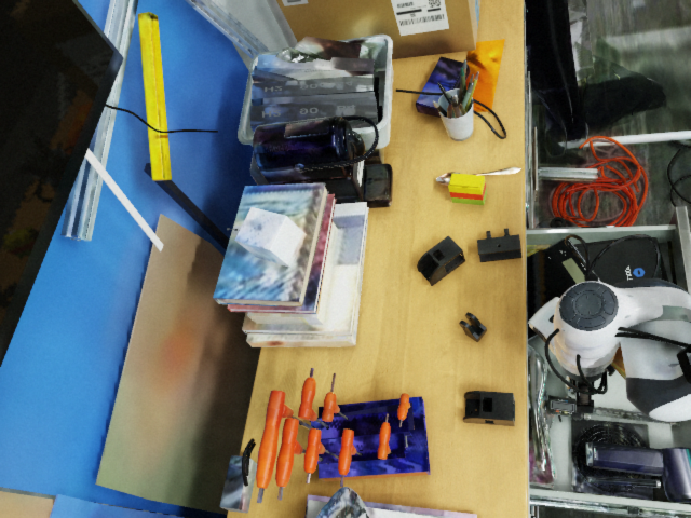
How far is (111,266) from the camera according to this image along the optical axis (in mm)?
1209

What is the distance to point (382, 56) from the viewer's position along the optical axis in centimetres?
130.4

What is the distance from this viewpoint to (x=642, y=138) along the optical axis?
2.132 meters

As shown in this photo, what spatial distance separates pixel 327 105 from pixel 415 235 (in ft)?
1.047

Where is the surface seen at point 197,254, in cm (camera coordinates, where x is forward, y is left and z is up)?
(140.8, 36.2, 1.2)

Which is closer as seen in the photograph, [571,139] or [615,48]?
[571,139]

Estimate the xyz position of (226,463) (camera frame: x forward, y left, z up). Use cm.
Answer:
(151.5, 31.3, -53.7)

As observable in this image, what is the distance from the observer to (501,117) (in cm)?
124.0

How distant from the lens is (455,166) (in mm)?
1216

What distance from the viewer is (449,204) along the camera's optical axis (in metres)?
1.177

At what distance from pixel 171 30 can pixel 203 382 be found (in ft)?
2.860

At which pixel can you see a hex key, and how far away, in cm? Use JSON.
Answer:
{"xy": [330, 399], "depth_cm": 87.4}

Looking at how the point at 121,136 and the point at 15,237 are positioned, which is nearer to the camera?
the point at 15,237

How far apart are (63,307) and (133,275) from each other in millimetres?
205

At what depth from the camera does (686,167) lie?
2064 mm

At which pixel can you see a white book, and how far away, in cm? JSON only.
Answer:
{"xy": [348, 271], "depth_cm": 110.1}

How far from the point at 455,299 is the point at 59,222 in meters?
0.754

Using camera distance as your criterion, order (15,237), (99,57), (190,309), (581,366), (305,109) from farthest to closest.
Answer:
1. (190,309)
2. (305,109)
3. (99,57)
4. (581,366)
5. (15,237)

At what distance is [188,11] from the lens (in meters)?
1.495
